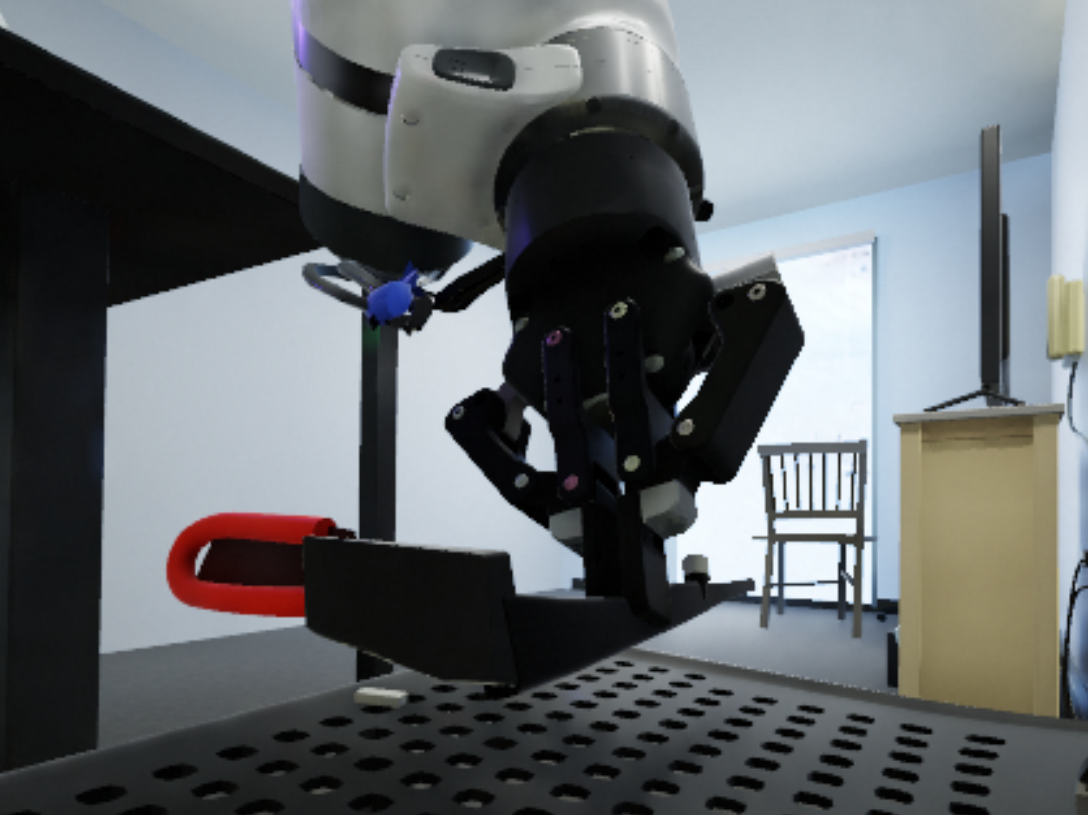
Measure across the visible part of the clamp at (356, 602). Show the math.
Actual size ≈ 13.6 cm
Edge pixels: (169, 583), (660, 633)
Size in the image = √((660 − 169)² + (633 − 583)²) = 494 px
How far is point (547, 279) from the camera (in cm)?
24.9
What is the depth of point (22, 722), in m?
0.474
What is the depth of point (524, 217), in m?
0.247
